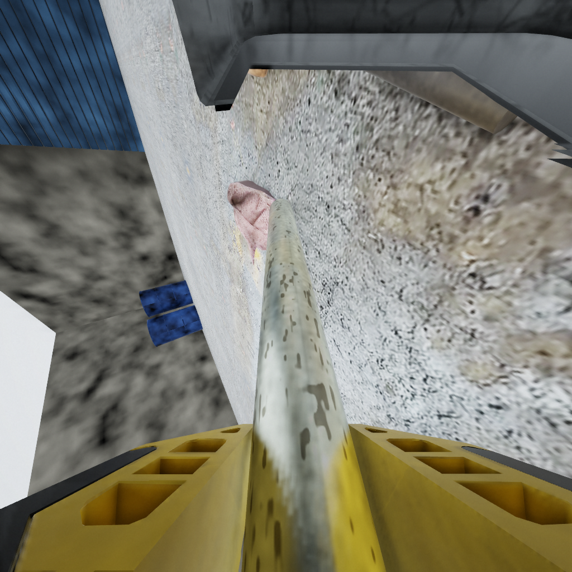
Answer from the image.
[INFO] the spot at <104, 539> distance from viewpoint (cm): 2.0
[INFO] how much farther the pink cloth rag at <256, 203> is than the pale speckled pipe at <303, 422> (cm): 28.0
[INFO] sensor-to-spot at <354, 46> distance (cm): 2.0
